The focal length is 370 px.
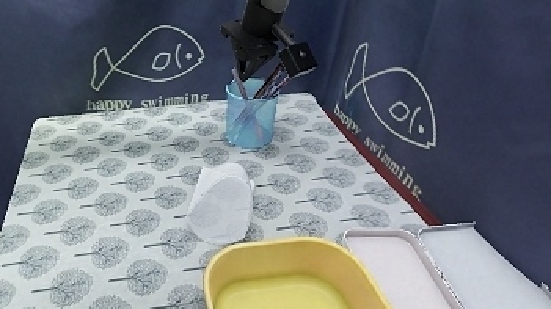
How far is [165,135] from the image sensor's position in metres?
0.659

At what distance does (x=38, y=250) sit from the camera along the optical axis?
416 mm

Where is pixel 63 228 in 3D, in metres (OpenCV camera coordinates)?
(-0.296, 0.103, 0.451)

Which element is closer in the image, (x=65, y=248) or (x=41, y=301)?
(x=41, y=301)

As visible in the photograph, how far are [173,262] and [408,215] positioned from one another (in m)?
0.333

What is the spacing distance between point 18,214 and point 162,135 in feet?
0.928

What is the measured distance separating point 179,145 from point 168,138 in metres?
0.029

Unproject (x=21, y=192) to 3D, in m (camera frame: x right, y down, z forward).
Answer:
(-0.397, 0.060, 0.488)

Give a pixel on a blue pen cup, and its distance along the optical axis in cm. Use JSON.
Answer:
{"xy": [247, 130], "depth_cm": 63.5}

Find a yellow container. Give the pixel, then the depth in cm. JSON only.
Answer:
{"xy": [313, 292], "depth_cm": 44.7}

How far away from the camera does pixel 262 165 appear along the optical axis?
628 mm

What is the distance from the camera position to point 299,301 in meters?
0.434

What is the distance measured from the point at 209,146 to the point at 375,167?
0.273 metres

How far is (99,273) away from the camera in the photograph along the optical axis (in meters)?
0.410

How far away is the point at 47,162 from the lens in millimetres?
551

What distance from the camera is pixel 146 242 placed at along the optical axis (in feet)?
1.509

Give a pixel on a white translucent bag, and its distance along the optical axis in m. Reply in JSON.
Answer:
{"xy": [209, 218], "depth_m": 0.508}

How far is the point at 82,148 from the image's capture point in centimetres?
59.5
